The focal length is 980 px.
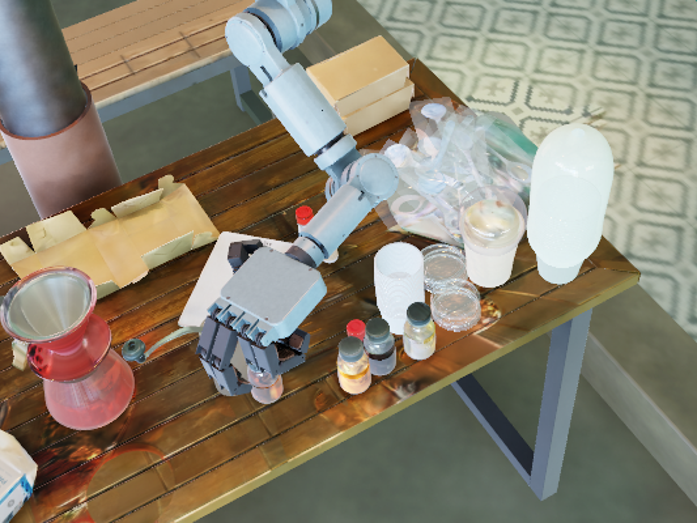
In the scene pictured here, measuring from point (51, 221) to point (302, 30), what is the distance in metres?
0.540

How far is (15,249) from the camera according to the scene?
4.977 feet

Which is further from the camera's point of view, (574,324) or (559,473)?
(559,473)

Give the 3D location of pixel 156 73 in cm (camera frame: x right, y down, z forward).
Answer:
(-44.6, -43.5, 226.7)

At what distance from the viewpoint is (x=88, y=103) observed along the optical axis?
157.6cm

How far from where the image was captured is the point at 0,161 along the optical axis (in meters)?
2.185

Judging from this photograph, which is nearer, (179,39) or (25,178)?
(25,178)

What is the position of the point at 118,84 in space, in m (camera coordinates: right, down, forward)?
(-0.531, -0.409, 2.253)

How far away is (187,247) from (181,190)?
13.3 centimetres

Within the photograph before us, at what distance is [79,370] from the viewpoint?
4.045 feet

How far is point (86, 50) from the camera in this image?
2.344m

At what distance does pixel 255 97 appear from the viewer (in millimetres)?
2766

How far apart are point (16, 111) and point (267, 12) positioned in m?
0.483

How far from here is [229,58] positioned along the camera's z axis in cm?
232.2

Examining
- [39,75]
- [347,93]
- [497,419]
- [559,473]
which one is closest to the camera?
[39,75]

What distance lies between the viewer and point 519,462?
201.4cm

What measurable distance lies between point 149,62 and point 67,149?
2.592ft
